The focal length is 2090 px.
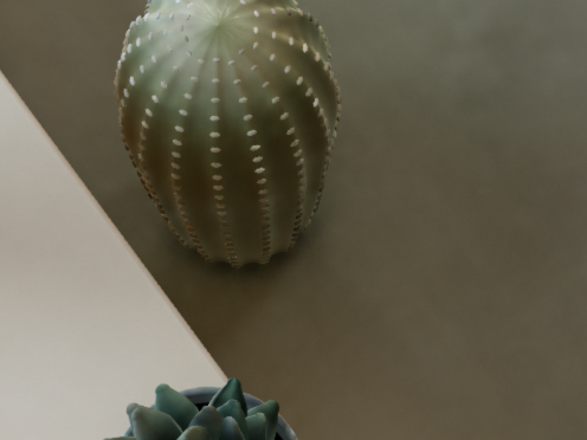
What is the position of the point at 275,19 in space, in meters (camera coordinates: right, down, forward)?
(-0.007, -0.076, 0.791)

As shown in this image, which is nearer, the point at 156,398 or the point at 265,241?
the point at 156,398

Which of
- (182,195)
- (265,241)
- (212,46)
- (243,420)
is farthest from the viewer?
(265,241)

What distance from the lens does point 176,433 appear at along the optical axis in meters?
0.626

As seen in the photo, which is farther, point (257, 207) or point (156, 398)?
point (257, 207)

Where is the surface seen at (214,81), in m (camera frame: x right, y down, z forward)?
(-0.029, -0.052, 0.779)

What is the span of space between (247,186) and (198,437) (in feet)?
0.744

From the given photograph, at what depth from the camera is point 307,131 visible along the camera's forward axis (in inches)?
32.18

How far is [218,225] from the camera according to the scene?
868mm

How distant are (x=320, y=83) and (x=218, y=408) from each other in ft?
0.716

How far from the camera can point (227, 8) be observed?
784mm

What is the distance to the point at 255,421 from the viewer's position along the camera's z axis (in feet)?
2.072

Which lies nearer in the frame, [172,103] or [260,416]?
[260,416]

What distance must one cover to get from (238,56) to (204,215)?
0.103 m

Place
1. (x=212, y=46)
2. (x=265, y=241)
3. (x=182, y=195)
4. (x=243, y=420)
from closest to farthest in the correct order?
1. (x=243, y=420)
2. (x=212, y=46)
3. (x=182, y=195)
4. (x=265, y=241)

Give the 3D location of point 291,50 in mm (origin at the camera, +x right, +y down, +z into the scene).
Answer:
(-1, -64, 792)

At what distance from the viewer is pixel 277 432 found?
65.6 cm

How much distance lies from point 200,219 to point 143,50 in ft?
0.322

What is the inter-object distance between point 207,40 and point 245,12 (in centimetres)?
1.9

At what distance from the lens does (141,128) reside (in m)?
0.815

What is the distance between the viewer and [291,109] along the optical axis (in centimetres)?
79.8

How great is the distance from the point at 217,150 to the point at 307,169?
6.3cm

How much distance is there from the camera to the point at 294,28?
79.7 centimetres
